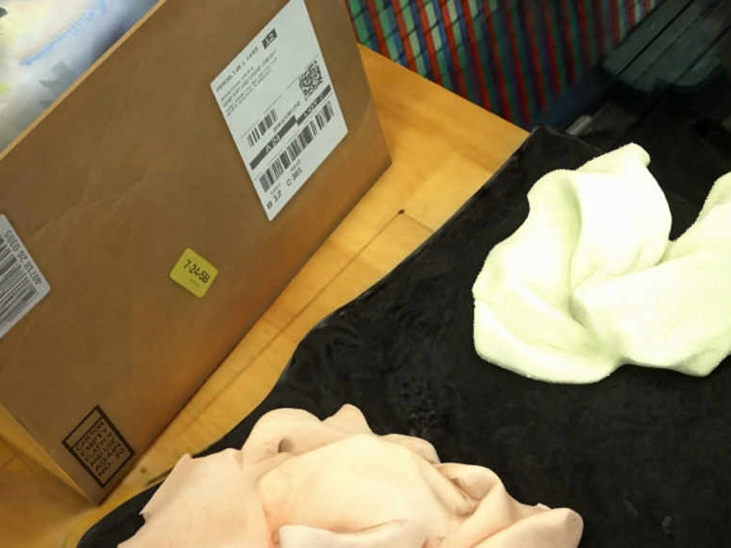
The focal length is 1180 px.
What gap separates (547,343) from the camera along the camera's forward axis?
88.9 cm

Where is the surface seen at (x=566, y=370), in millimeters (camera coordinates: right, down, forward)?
(149, 72, 870)

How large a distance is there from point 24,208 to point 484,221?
0.399 m

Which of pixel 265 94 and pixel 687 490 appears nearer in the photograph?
pixel 687 490

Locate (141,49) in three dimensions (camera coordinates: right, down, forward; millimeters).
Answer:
(-142, -142, 749)

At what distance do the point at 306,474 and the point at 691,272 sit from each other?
0.313 meters

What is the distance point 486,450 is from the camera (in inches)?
33.73

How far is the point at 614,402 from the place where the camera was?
85.6 cm

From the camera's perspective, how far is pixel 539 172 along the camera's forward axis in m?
0.995

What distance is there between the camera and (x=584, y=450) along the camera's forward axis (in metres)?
0.840

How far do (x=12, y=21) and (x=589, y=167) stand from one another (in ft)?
1.536

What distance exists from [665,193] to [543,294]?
14.3 centimetres

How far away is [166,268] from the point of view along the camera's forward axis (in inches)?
33.73

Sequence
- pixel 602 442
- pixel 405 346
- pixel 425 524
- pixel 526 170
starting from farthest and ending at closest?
pixel 526 170 → pixel 405 346 → pixel 602 442 → pixel 425 524

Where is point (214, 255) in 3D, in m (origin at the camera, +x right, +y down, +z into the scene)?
(-0.115, -0.014, 0.896)

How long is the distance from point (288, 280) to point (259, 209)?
9.4cm

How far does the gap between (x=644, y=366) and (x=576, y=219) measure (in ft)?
0.453

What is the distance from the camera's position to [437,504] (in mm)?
778

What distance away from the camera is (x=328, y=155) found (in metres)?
0.964

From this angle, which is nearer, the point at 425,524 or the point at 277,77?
the point at 425,524

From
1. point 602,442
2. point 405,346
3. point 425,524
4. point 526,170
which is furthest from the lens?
point 526,170

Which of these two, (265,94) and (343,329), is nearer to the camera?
(265,94)

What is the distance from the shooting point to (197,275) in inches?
34.92
